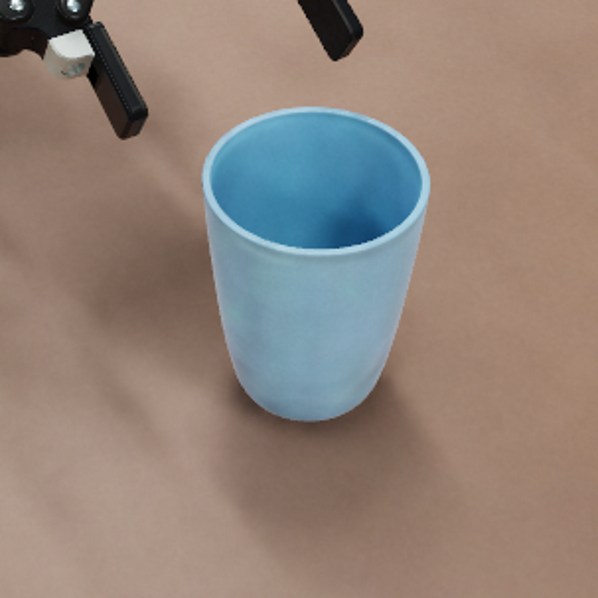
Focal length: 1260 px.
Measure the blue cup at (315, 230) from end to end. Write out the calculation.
Actual size ≈ 11.8 cm
Opposite edges: (315, 106), (315, 420)
Size in pixels = 420 - 106 = 314 px
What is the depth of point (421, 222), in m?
0.431
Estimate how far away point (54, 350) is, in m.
0.515
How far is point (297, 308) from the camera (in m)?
0.429
